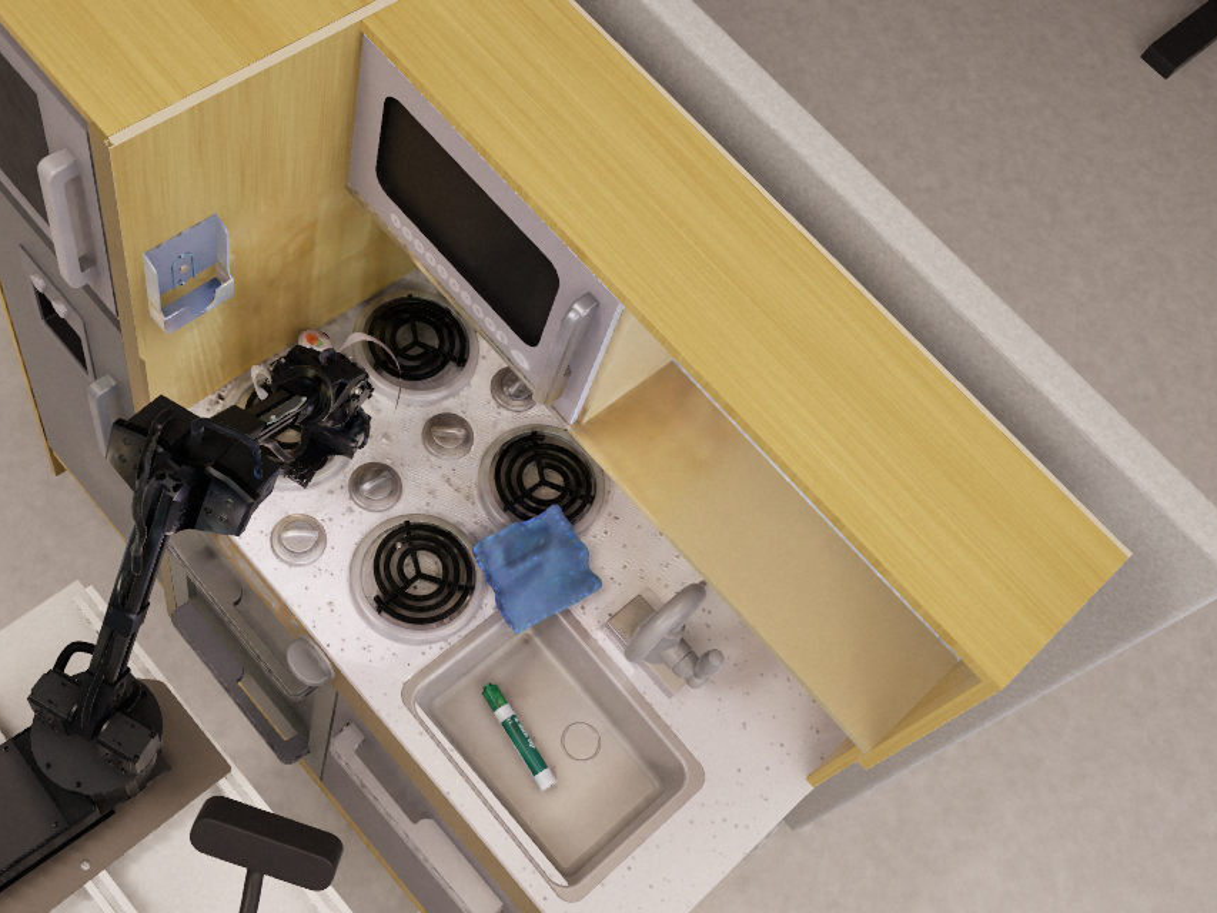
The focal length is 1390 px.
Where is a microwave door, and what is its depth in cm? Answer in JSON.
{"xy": [548, 288], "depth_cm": 110.7}
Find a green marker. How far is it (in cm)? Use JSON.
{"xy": [517, 739], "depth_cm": 136.5}
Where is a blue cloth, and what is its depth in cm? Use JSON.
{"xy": [525, 568], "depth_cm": 137.2}
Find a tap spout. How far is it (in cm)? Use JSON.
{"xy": [678, 616], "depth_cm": 119.3}
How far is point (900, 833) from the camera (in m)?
1.987
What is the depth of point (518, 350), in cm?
119.0
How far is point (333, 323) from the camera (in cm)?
146.7
